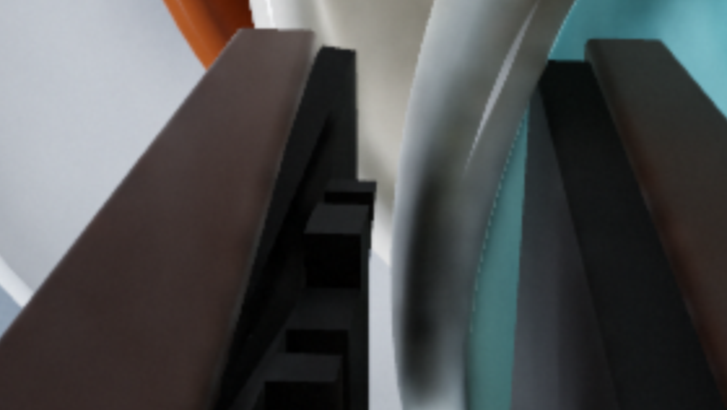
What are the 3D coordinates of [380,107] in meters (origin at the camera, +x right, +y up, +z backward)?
(0.002, 0.011, -0.125)

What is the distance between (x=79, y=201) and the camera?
156 mm

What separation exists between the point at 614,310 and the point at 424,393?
25mm

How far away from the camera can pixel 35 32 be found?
14.4cm

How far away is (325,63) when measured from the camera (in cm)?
5.6

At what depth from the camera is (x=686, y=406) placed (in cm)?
3.2

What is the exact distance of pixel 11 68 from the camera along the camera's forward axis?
0.14 metres

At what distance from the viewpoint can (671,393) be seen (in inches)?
1.28

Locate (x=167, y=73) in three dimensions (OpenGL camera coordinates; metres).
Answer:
(-0.027, 0.018, -0.157)

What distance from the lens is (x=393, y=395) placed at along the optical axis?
18.3cm

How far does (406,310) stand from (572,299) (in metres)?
0.02

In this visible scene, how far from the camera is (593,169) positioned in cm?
4.6

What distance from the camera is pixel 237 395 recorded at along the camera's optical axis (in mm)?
34

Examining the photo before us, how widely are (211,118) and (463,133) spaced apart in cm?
1.1

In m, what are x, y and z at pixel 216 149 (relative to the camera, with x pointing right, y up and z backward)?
(-0.006, 0.002, -0.046)
